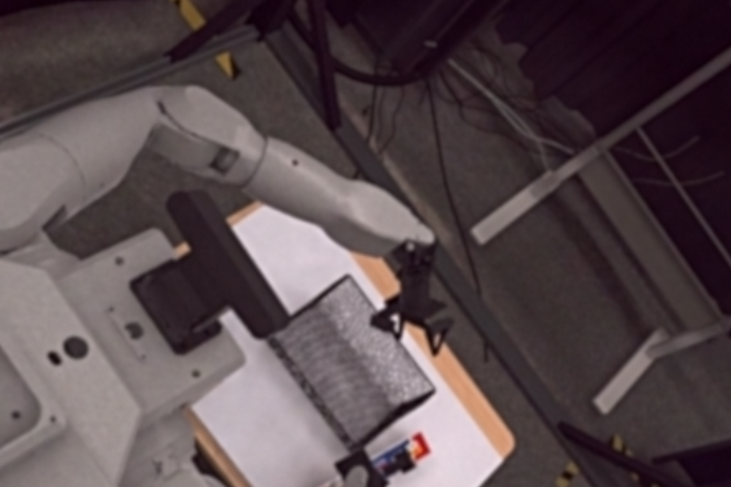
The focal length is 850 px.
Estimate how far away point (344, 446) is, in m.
1.77
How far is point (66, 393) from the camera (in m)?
0.78
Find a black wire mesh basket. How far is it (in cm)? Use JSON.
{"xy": [399, 415], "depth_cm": 176.2}
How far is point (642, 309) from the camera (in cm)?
334.7
